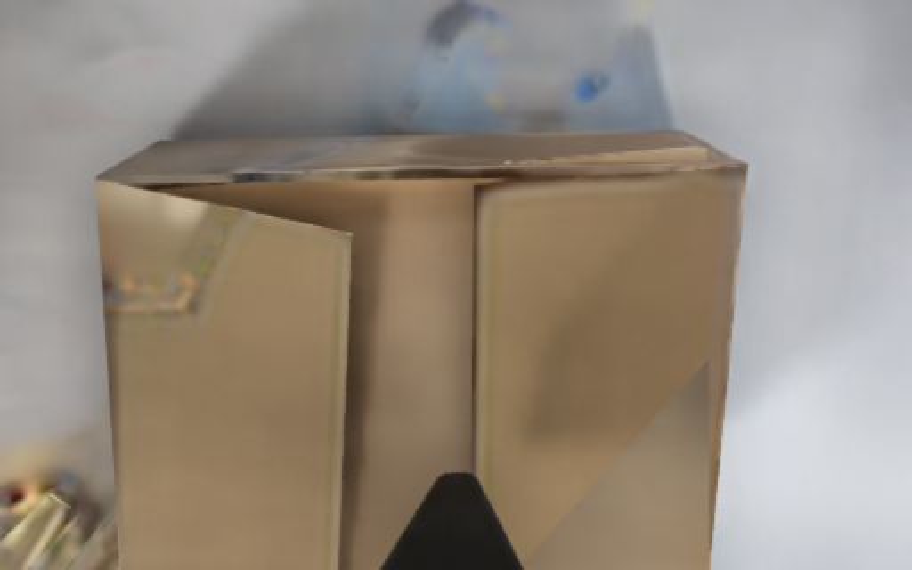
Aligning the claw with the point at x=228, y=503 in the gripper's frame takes 33 millimeters left and 11 millimeters down.
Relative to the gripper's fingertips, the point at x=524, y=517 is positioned 9 millimeters right, 11 millimeters down and 11 millimeters forward.
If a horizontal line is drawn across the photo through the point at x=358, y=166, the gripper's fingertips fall below it.
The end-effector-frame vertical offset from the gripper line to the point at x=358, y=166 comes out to 33 millimeters up.
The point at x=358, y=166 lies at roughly 128 millimeters from the camera.
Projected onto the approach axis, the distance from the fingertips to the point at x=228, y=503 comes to 13 millimeters.
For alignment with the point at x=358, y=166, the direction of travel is left.
